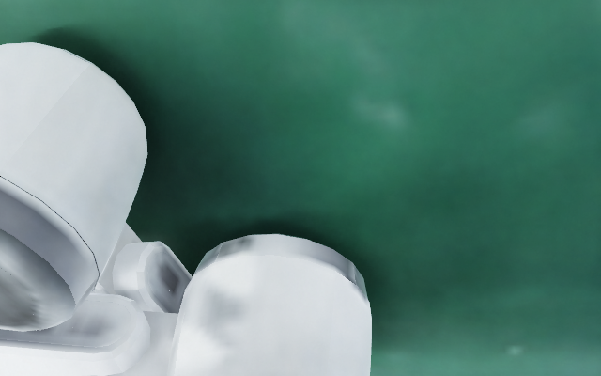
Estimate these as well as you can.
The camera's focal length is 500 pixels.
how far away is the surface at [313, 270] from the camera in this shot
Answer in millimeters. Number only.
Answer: 142
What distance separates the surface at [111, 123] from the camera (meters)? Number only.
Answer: 0.129
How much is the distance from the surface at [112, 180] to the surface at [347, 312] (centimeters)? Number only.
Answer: 7.2
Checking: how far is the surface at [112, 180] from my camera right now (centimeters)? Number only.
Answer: 12.5
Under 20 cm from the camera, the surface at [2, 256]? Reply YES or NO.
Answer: YES
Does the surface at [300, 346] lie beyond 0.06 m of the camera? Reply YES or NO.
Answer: YES
